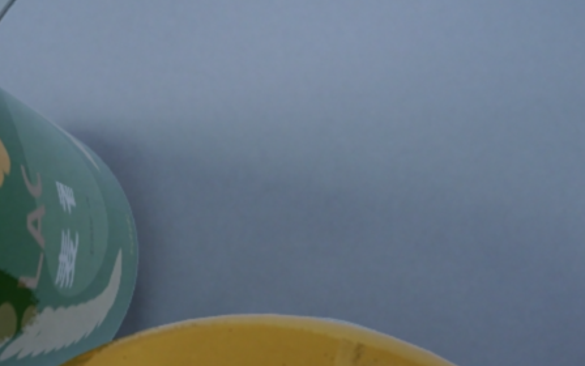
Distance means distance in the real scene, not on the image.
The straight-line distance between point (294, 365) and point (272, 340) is 0.3 centimetres.
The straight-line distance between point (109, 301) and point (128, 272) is 1.3 centimetres.
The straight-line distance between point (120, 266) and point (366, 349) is 13.4 centimetres.
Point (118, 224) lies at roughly 19.7 centimetres from the camera.
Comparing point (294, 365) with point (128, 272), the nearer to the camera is point (294, 365).
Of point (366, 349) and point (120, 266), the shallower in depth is point (366, 349).
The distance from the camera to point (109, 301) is 19.3 centimetres.
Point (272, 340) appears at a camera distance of 7.0 centimetres.
